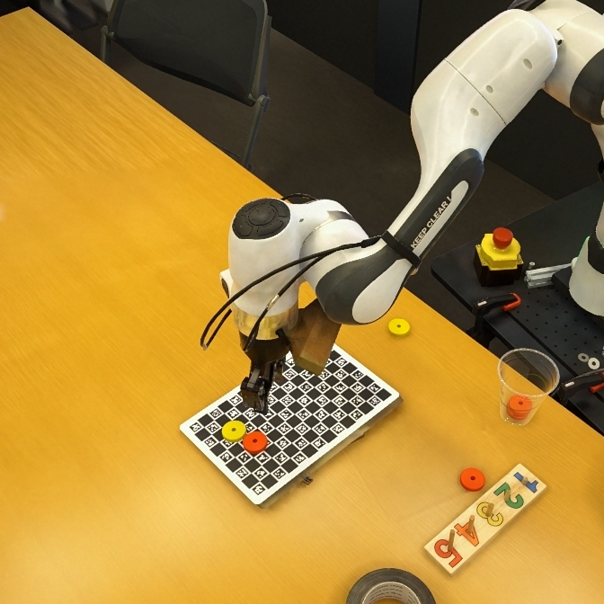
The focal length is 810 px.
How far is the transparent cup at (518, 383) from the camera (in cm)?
128.9
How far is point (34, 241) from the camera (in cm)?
158.8
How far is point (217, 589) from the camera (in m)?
1.11
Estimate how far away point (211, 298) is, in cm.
148.8
